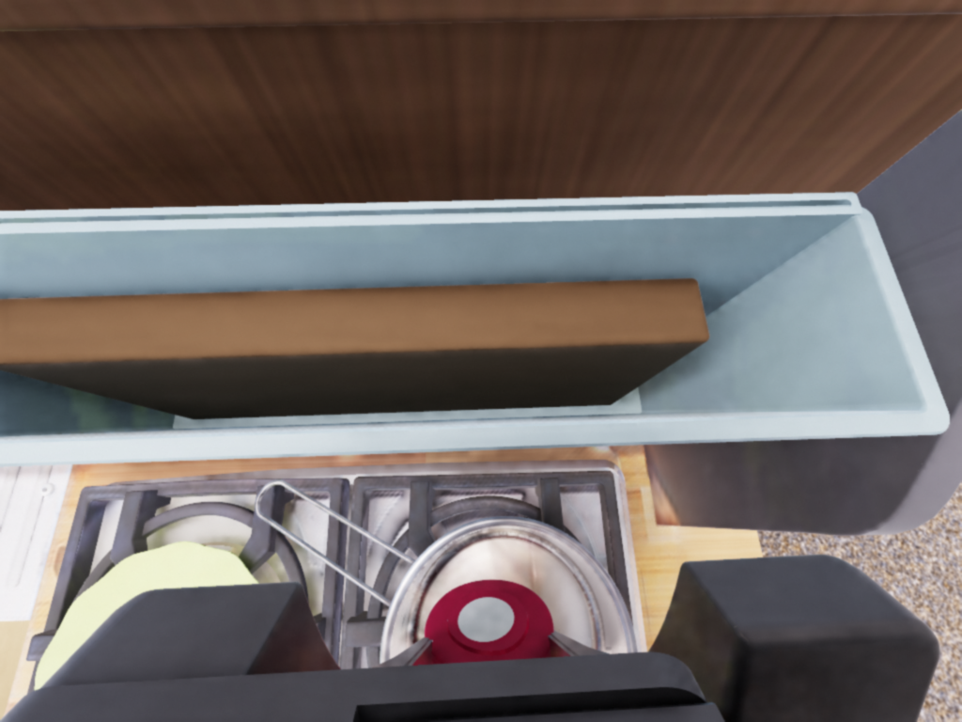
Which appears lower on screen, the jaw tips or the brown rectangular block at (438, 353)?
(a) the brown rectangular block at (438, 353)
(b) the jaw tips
b
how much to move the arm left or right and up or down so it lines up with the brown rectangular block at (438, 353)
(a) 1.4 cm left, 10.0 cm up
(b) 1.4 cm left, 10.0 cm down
a
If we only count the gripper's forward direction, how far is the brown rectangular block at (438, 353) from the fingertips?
0.5 cm
